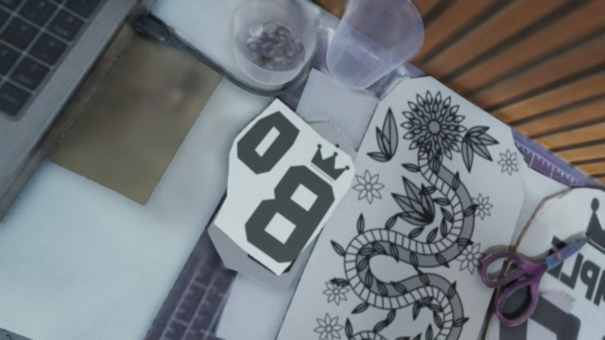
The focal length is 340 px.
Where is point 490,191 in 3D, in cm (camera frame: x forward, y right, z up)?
(29.6, 16.6, -1.9)

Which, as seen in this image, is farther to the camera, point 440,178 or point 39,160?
point 440,178

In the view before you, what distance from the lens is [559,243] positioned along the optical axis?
310 millimetres

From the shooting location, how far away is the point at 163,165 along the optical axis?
234 millimetres

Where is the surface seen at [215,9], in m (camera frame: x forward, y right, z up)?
(0.259, -0.067, 0.123)

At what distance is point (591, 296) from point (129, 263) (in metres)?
0.399

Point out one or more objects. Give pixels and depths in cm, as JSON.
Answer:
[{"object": "purple cutting mat", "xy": [203, 288], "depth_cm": 23.1}, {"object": "translucent cup", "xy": [353, 45], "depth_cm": 22.4}, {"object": "brown envelope", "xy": [106, 153], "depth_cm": 22.6}, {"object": "small number transfer paper", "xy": [269, 217], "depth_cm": 24.2}]

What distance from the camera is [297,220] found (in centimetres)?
24.7

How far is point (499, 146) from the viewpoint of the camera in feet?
1.000

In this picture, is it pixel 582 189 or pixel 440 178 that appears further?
pixel 582 189

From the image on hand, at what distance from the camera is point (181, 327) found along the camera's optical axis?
0.738 ft

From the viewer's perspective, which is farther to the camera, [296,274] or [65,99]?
[296,274]

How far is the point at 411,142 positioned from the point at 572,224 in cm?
18.2

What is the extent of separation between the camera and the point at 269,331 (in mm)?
238

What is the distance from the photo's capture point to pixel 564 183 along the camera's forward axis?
326 millimetres

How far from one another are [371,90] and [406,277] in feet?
0.509

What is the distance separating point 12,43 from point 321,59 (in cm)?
20.4

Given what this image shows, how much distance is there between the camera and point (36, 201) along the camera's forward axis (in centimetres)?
21.4
